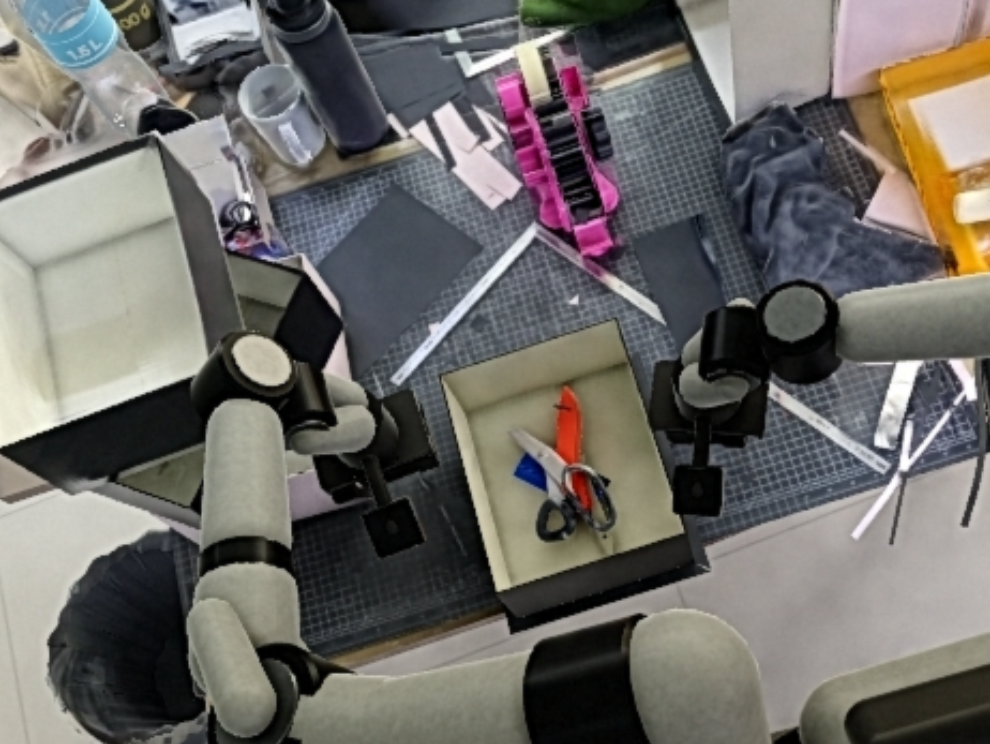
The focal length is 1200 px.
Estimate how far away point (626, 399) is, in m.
1.31
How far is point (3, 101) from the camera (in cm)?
159.1
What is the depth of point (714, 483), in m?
1.01
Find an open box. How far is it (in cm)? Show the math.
Pixel: (88, 397)
Endpoints: (64, 165), (140, 471)
Span in pixels = √((140 − 64)² + (471 − 165)²) = 315 px
Real span ≈ 29.2 cm
Distance = focal length × real span ÷ span in pixels = 1200 × 29.2 ÷ 315 = 111.2 cm
